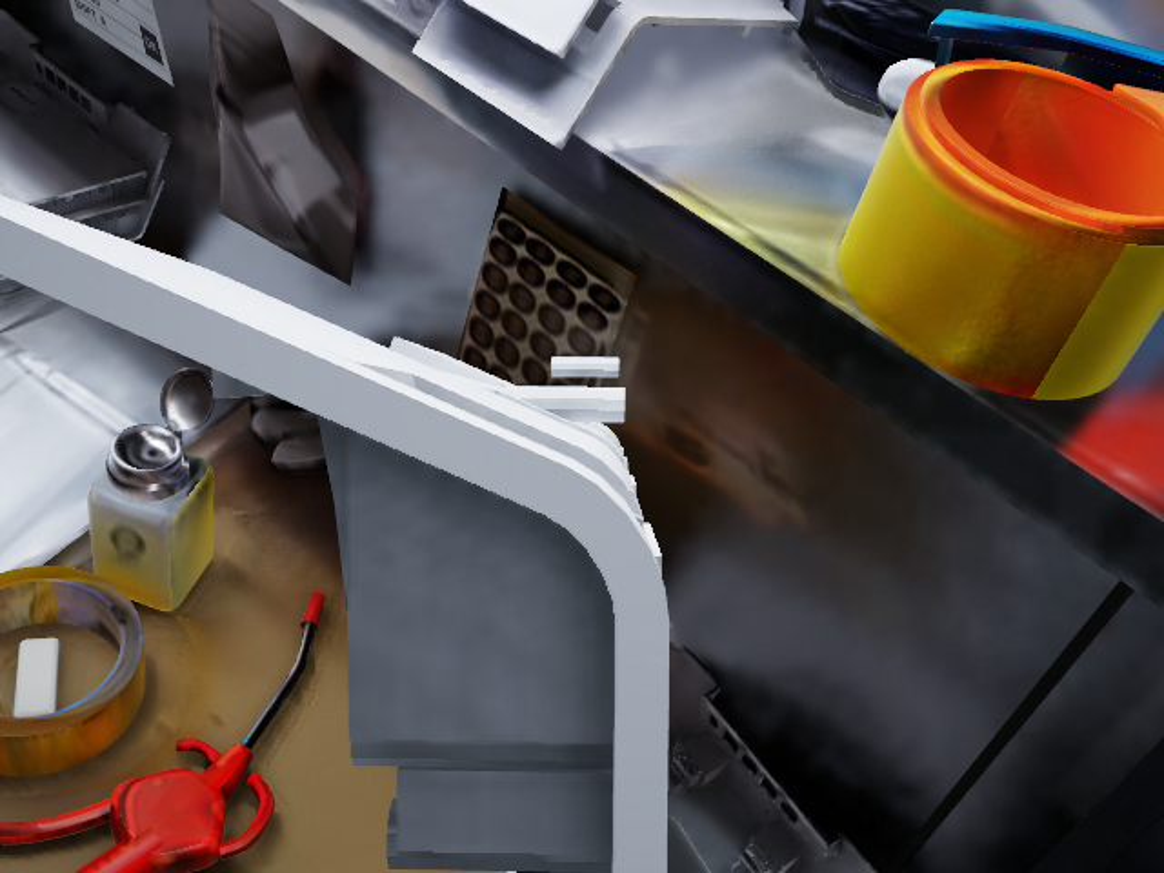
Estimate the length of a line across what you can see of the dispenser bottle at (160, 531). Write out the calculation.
Physical size ≈ 6.7 cm
Endpoints: (89, 531), (212, 531)
Size in the image = 212 - 89 = 123 px
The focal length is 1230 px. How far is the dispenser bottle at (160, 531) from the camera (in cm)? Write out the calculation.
Distance = focal length * physical size / size in the image = 1230 * 6.7 / 123 = 67.0 cm
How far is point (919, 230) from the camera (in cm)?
32.0
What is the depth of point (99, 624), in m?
0.675
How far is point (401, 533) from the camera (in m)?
0.062
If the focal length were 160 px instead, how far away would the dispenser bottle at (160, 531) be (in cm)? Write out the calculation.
Distance = focal length * physical size / size in the image = 160 * 6.7 / 123 = 8.7 cm
